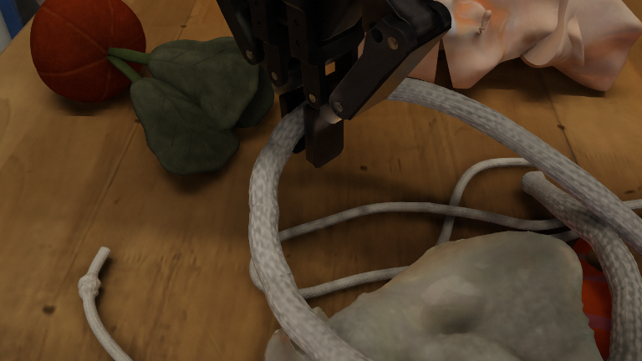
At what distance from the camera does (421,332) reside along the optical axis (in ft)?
0.627

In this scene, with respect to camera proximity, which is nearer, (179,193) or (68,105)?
(179,193)

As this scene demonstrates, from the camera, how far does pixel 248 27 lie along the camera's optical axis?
24.0 cm

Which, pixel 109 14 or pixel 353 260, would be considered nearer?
pixel 353 260

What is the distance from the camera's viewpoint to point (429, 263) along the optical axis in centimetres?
21.6

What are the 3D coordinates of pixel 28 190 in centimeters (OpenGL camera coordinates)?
(-18.7, -0.7, -32.0)

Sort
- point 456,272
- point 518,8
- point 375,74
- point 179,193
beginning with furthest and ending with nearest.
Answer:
point 518,8
point 179,193
point 456,272
point 375,74

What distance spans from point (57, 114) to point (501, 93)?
0.335m

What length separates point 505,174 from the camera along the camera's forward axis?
0.321 meters

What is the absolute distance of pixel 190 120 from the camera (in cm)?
32.8

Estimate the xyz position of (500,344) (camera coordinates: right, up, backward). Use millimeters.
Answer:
(63, -57, -174)

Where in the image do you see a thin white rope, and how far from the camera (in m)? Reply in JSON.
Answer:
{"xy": [422, 206], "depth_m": 0.290}

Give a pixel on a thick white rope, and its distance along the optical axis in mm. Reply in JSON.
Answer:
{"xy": [622, 282], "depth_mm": 214}

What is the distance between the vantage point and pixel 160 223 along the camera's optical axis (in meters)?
0.299

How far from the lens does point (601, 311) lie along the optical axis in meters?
0.220

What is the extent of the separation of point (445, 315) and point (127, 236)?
18.9 centimetres

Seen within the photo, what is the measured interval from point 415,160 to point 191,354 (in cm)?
18.2

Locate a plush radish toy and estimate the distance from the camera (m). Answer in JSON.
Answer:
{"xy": [228, 96], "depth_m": 0.330}

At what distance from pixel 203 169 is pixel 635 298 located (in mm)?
237

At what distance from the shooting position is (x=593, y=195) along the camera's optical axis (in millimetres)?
236
